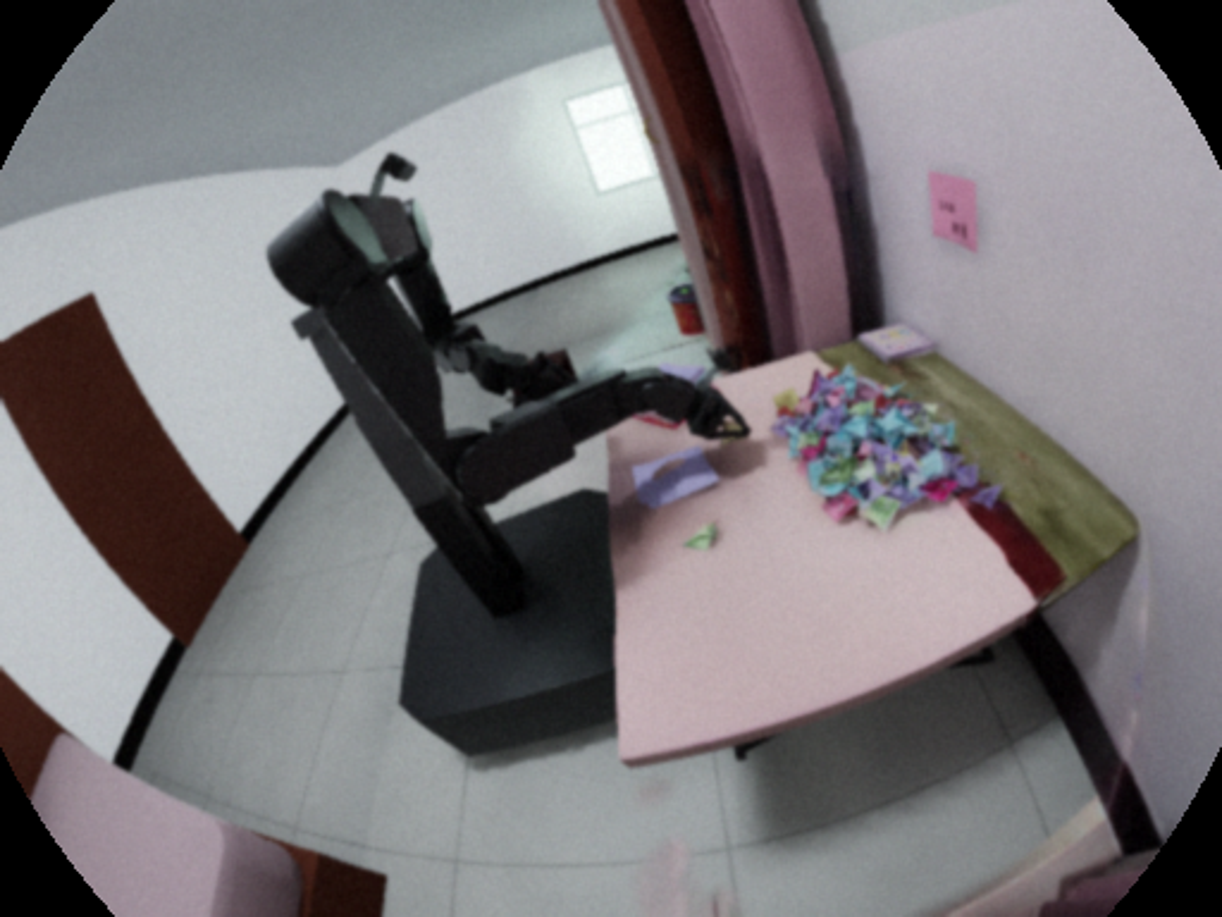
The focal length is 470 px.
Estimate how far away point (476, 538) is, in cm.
89.9
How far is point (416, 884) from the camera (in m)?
0.692
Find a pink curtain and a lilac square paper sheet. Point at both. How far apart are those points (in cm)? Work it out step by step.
Pink curtain: at (819, 206), depth: about 88.6 cm
Lilac square paper sheet: at (676, 481), depth: about 82.3 cm
Difference across the image: about 71.7 cm
Depth difference = 88.6 - 82.3 = 6.3 cm
Distance = sqrt(difference across the image^2 + depth difference^2) = sqrt(71.7^2 + 6.3^2) = 72.0 cm
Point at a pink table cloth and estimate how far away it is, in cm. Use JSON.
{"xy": [726, 677], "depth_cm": 49.5}
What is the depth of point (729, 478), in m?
0.784
